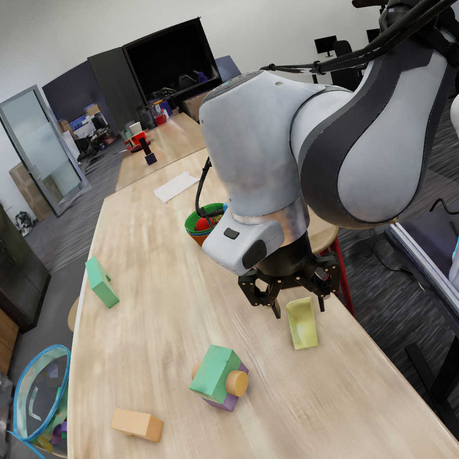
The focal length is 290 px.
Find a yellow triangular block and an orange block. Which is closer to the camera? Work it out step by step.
Yellow triangular block: pixel (305, 339), depth ~ 43.9 cm
Orange block: pixel (147, 422), depth ~ 34.6 cm
Depths: 34.6 < 43.9
Answer: orange block
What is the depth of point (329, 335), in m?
0.445
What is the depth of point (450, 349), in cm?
76.9
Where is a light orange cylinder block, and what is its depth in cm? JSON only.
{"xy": [235, 381], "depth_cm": 36.2}
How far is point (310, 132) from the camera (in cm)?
20.4
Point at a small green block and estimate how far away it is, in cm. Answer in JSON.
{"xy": [223, 361], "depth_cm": 37.3}
